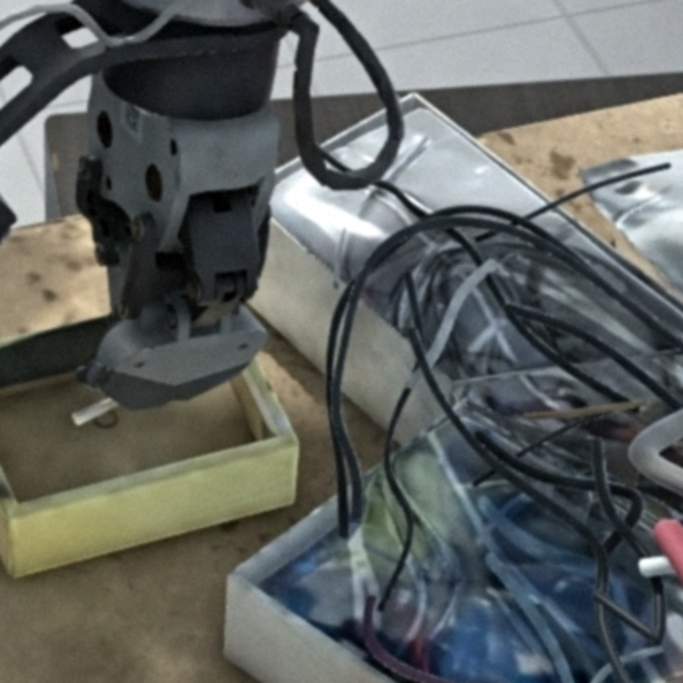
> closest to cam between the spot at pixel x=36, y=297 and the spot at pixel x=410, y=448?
the spot at pixel x=410, y=448
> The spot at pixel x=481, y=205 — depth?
approximately 31.0 inches
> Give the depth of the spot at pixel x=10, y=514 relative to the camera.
approximately 28.1 inches
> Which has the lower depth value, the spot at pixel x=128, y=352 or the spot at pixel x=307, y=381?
the spot at pixel x=128, y=352
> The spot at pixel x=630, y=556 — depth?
approximately 27.7 inches
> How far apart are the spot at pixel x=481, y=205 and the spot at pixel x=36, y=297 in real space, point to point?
approximately 7.2 inches
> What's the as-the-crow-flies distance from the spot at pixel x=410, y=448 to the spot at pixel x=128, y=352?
approximately 4.1 inches
